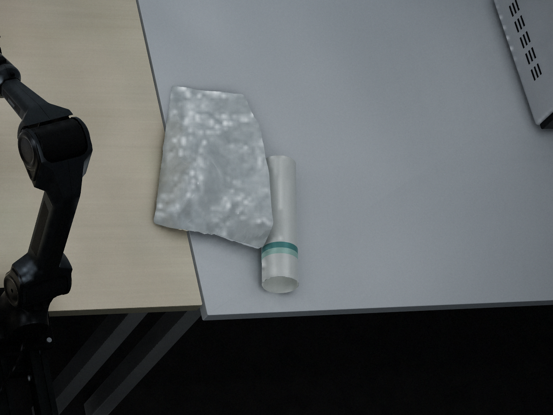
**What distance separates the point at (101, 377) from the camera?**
3.71 meters

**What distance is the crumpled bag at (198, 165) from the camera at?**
3.05 meters

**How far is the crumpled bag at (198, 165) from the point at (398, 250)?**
0.46 meters

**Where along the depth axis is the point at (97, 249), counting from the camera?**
2.99 meters

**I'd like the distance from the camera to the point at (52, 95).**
3.10 meters

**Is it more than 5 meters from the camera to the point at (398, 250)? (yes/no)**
No

